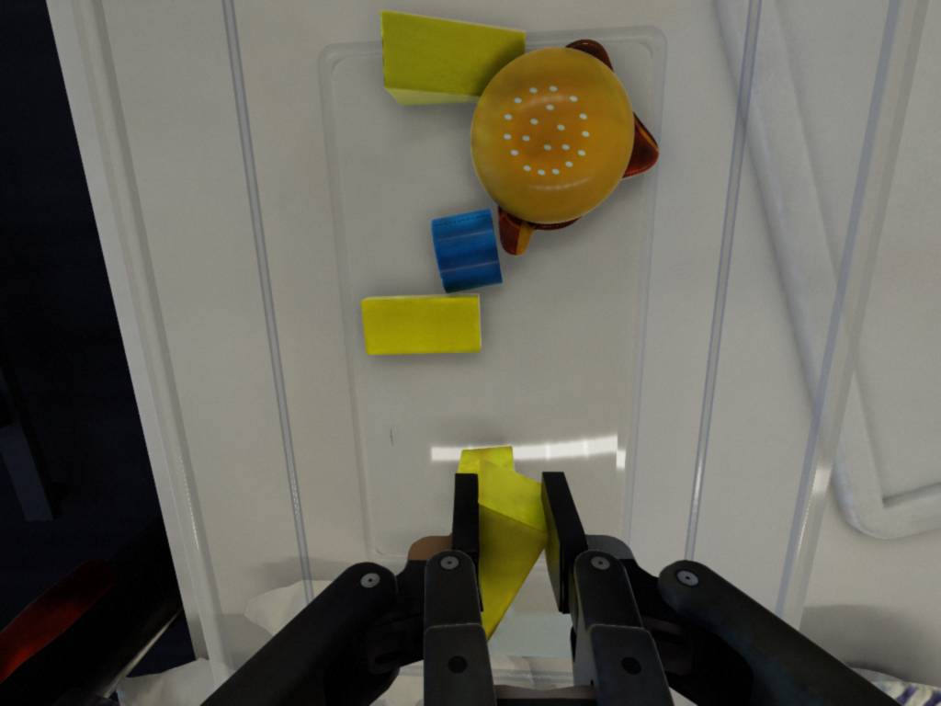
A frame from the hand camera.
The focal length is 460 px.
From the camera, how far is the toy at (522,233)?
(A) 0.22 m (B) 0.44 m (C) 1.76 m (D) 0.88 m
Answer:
A
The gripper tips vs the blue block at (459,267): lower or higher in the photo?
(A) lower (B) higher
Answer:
A
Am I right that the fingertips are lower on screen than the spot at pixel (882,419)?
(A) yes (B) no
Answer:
A
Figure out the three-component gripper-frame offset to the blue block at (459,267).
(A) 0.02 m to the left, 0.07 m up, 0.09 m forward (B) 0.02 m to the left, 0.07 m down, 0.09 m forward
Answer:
A
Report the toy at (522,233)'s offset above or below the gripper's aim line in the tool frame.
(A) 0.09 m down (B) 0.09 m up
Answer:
B
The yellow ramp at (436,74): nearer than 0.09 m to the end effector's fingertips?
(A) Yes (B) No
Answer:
B
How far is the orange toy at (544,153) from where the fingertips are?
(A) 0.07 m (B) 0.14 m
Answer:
B
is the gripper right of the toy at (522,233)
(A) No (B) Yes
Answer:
A
